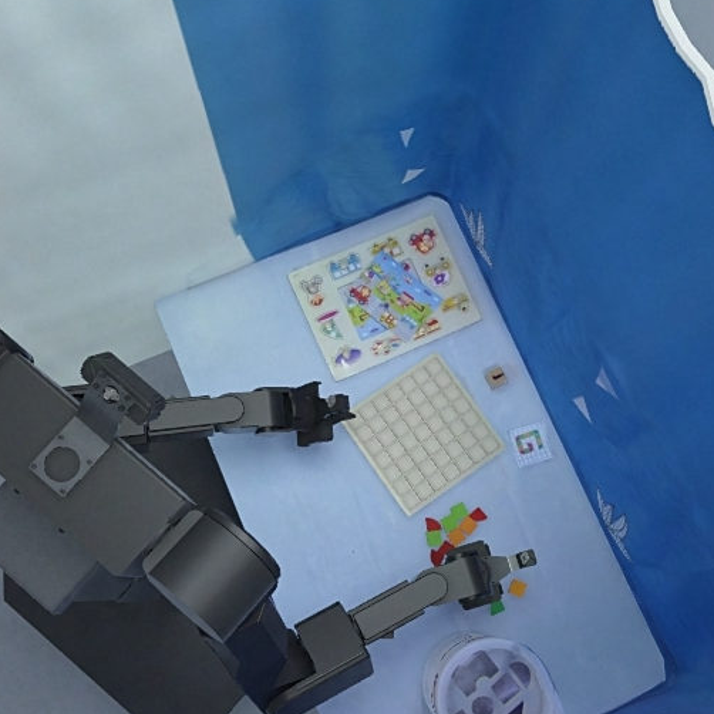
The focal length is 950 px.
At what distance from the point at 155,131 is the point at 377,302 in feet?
2.044

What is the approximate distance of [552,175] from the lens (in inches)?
49.22

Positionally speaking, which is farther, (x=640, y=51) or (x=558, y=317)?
(x=558, y=317)

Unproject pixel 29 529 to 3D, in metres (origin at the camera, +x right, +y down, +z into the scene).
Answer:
(-0.397, 0.209, 1.145)

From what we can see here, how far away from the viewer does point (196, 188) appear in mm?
1411

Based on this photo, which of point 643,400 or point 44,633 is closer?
point 643,400

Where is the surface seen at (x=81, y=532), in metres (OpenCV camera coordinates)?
(-0.300, 0.192, 1.031)

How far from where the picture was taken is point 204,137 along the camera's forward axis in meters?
1.292

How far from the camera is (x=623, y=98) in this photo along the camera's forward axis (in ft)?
3.304

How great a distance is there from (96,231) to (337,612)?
2.178 feet

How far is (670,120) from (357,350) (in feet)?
2.839

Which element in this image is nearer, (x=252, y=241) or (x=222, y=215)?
(x=222, y=215)

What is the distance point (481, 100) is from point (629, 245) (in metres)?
0.385

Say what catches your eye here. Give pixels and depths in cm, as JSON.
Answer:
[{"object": "cream puzzle board", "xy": [357, 303], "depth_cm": 174.9}, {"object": "beige wooden grid board", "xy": [398, 435], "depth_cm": 169.4}, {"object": "white shape sorter", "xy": [548, 703], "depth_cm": 138.6}]

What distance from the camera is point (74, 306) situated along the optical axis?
5.398 ft

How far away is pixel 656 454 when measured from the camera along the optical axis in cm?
131.9

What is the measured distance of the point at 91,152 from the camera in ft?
3.998

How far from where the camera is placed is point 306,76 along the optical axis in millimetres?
1260
